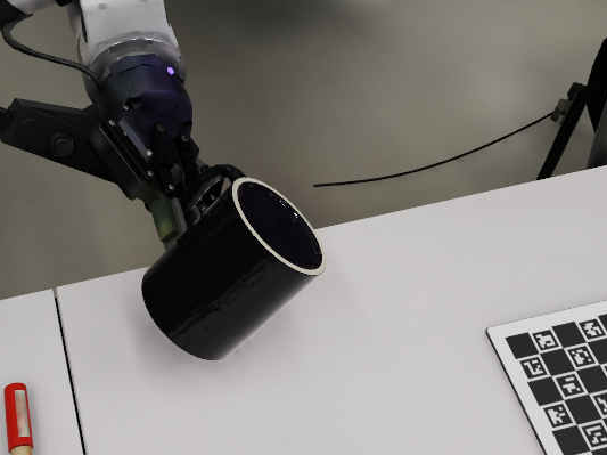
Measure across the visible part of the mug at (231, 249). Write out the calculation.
Actual size ≈ 12.2 cm
Endpoints: (153, 320), (287, 199)
Size in the image = √((287 − 153)² + (320 − 199)²) = 181 px
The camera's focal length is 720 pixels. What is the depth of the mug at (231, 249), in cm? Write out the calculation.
Distance = focal length × actual size ÷ size in the image = 720 × 12.2 ÷ 181 = 48.5 cm
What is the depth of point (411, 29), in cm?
213.3
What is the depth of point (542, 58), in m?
2.085
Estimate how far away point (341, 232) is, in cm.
63.2
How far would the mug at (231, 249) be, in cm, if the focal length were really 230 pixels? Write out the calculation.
Distance = focal length × actual size ÷ size in the image = 230 × 12.2 ÷ 181 = 15.5 cm
